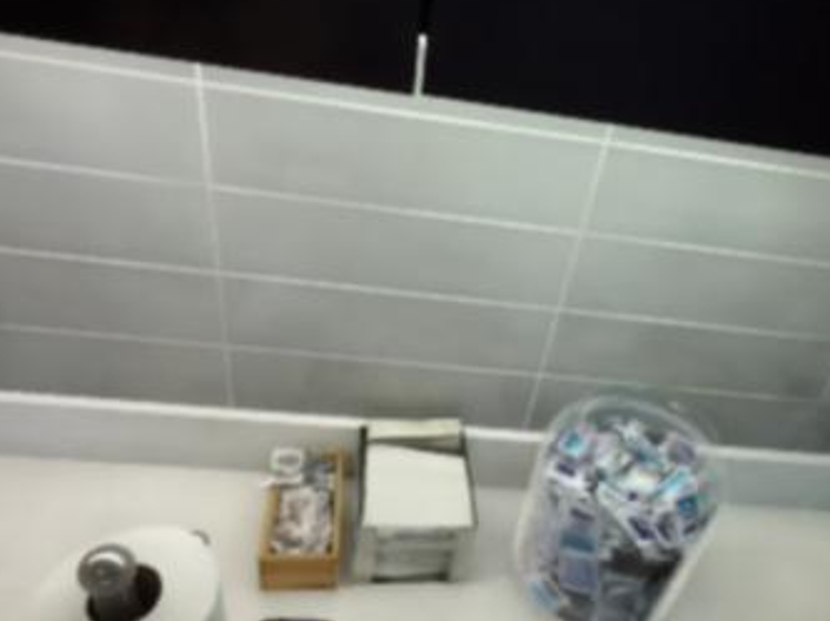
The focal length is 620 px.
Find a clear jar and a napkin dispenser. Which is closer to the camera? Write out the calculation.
Clear jar: at (624, 567), depth ≈ 65.9 cm
Napkin dispenser: at (424, 495), depth ≈ 75.5 cm
Comparison: 65.9 < 75.5
Closer: clear jar
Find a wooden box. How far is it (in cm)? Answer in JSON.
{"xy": [295, 572], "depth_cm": 72.1}
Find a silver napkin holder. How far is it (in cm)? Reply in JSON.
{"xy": [367, 544], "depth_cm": 71.5}
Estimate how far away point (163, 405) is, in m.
0.820
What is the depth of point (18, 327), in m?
0.744
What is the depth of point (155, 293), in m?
0.727
